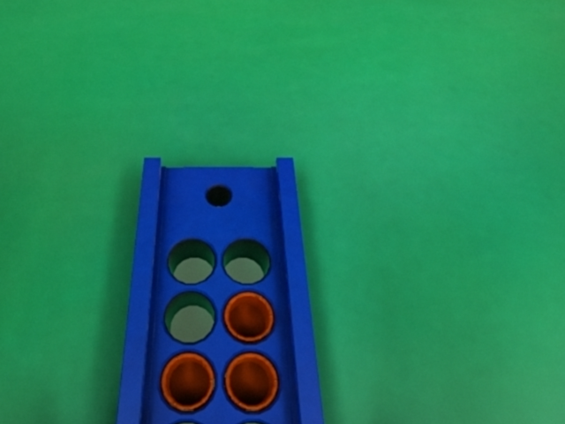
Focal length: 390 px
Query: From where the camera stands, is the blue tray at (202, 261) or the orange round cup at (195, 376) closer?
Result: the orange round cup
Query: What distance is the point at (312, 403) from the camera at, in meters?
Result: 0.12 meters
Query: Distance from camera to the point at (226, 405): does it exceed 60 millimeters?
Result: yes
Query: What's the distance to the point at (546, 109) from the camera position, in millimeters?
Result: 244 millimeters
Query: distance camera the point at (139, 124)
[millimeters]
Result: 199 millimeters
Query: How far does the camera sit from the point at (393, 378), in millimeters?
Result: 161 millimeters
